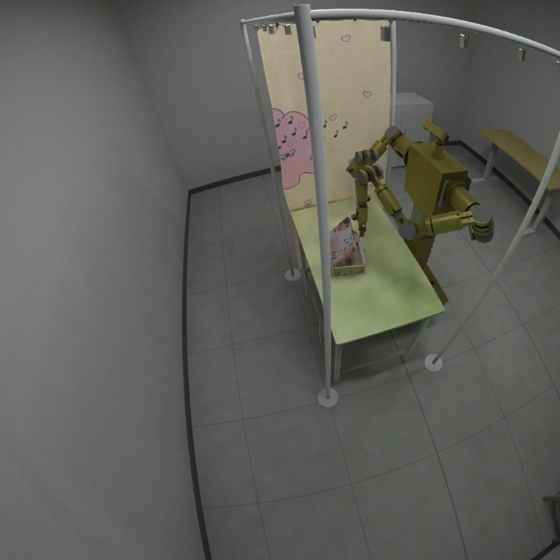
Query: Tell me which of pixel (218,463) and the pink floral butterfly box at (349,240) is more distant from the lens.
Result: That's pixel (218,463).
Query: closest to cam between pixel (401,434) and pixel (224,248)?
Result: Pixel (401,434) is nearer the lens.
Query: Is pixel (453,266) at less than 3 m from the camera? Write 1 for yes and 0 for no.
Result: 1
